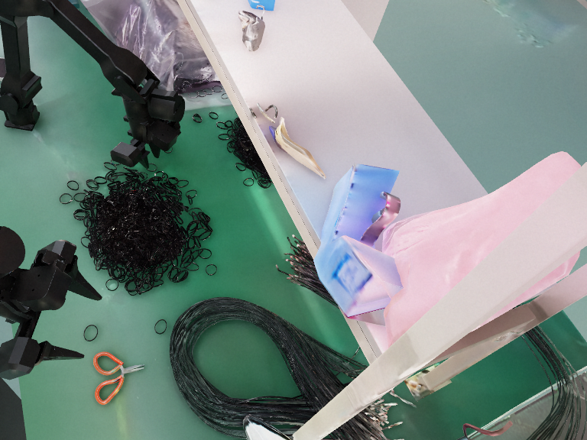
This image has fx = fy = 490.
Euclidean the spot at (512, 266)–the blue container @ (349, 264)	255 mm
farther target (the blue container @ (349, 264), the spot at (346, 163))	the spot at (346, 163)
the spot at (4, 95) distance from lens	1113 mm
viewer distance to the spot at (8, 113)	1184 mm
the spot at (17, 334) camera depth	625 mm
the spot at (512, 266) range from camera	347 mm
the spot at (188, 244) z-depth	1096 mm
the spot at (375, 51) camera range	963 mm
